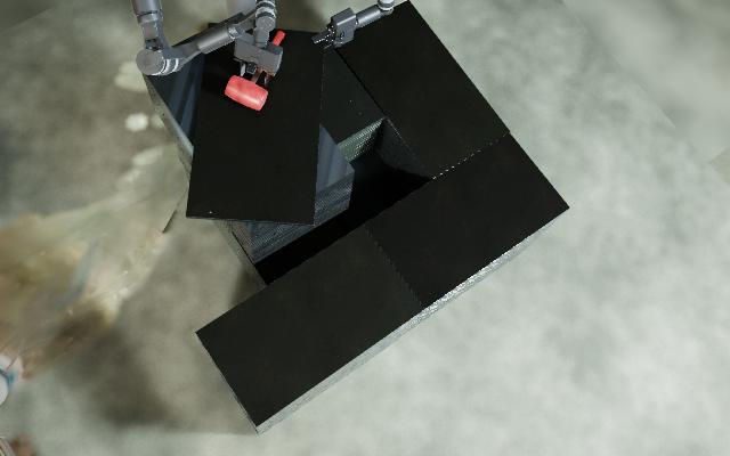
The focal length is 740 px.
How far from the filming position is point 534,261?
10.856 feet

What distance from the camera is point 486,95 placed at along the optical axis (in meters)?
3.557

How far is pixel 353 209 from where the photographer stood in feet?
9.744

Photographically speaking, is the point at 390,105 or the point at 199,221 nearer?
the point at 390,105

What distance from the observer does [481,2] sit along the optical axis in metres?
3.727

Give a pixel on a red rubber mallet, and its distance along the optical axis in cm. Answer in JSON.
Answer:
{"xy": [246, 88], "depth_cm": 231.4}

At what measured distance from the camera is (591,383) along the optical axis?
3158 mm

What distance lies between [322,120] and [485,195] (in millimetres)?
668

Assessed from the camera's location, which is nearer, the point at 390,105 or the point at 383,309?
the point at 383,309

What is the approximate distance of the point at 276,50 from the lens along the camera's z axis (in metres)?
2.264

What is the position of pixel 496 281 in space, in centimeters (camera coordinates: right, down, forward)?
(58.3, 23.5, 326.0)

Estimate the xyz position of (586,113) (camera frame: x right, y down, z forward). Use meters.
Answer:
(1.081, -0.559, 3.587)

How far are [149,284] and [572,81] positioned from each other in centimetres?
222.0

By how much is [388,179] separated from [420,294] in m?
0.632

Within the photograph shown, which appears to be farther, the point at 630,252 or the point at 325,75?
the point at 630,252

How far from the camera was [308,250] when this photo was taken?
2.893m

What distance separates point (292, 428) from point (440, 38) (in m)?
1.982

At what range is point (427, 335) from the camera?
3.146 metres
